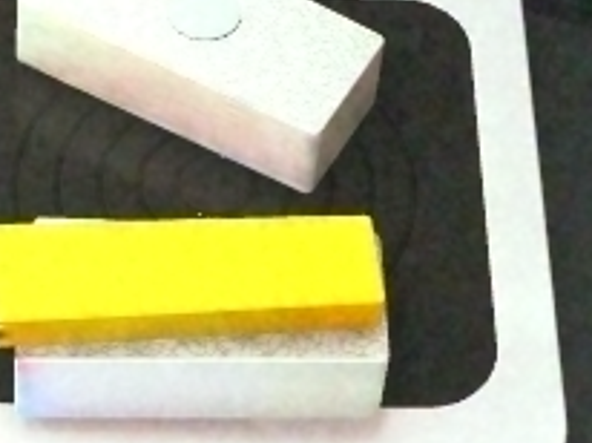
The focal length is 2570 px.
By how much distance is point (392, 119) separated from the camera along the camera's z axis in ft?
1.85

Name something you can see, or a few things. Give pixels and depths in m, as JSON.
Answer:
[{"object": "small white block", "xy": [107, 378], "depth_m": 0.495}, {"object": "yellow block", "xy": [225, 289], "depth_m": 0.491}]

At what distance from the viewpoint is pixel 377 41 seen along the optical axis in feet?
1.80

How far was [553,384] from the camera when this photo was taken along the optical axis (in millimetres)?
522

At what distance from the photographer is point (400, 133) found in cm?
56.0

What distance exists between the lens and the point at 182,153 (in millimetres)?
551

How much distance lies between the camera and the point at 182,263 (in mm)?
494

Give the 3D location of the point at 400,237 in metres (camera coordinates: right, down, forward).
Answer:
(0.022, 0.003, 0.542)

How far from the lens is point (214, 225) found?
500mm

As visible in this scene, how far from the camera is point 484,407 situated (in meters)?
0.52
